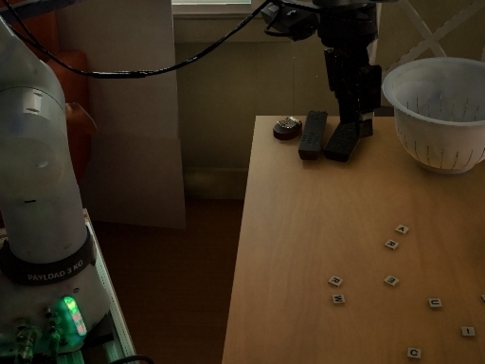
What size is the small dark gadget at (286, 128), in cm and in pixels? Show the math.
Real size ≈ 6.3 cm
Opposite edges: (272, 128), (302, 128)
Size in pixels = 302 - 272 = 30 px
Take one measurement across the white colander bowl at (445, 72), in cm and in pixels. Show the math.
Real size ≈ 23.8 cm
Opposite edges: (433, 58), (433, 172)
Size in pixels = 172 - 58 = 114 px
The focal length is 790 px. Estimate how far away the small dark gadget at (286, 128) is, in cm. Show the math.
Distance from the camera = focal length · real size / size in pixels = 790 · 6.3 / 30 = 165.9 cm
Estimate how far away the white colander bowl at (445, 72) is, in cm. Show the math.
Distance from the camera = focal length · real size / size in pixels = 790 · 23.8 / 114 = 164.9 cm
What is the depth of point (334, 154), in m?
1.593
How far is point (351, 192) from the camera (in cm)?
151.2
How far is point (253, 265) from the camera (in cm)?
135.3
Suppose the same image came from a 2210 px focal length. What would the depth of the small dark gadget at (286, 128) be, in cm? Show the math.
Distance from the camera = focal length · real size / size in pixels = 2210 · 6.3 / 30 = 464.1 cm
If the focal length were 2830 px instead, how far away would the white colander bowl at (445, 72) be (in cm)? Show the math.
Distance from the camera = focal length · real size / size in pixels = 2830 · 23.8 / 114 = 590.8 cm
